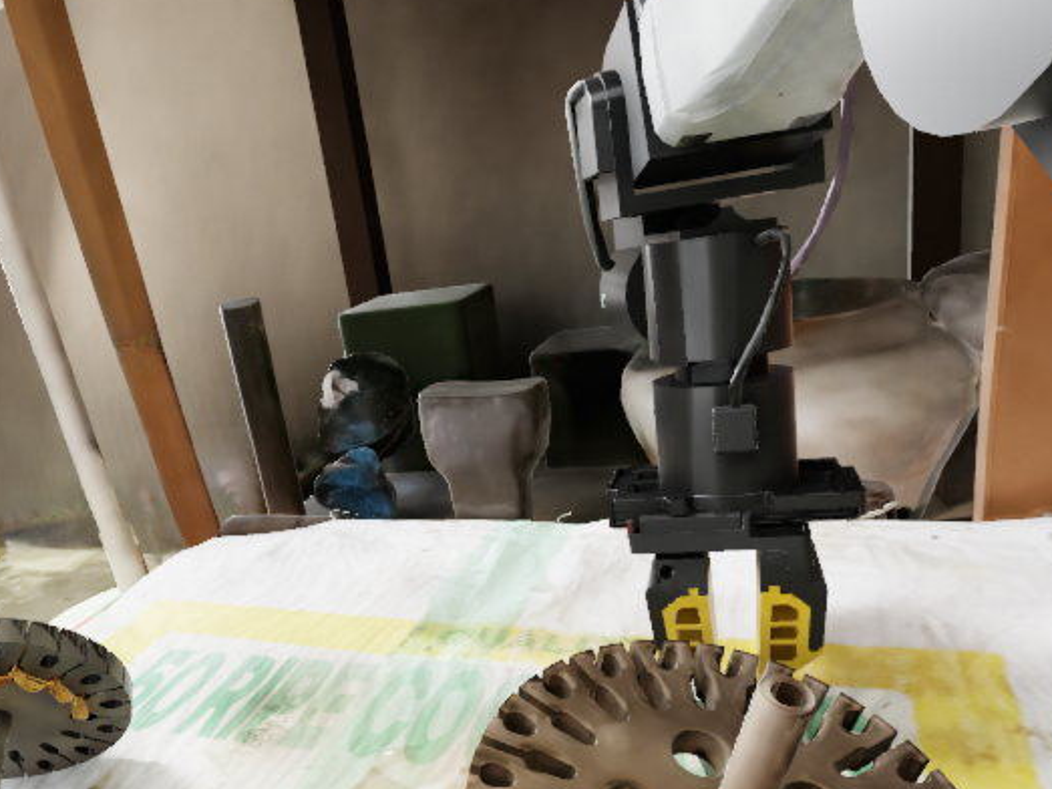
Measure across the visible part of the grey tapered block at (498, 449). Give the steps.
Actual span ≈ 9.5 cm
Endpoints: (428, 453), (546, 448)
Apparent span = √((546 - 428)² + (453 - 448)²) = 118 px
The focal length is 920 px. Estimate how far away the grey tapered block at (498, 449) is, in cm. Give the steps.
Depth = focal length · actual span / apparent span = 920 · 9.5 / 118 = 74.1 cm
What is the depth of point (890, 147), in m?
1.005
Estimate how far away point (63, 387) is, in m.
1.198
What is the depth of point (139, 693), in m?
0.550
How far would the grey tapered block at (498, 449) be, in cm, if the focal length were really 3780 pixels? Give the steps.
Depth = focal length · actual span / apparent span = 3780 · 9.5 / 118 = 304.3 cm
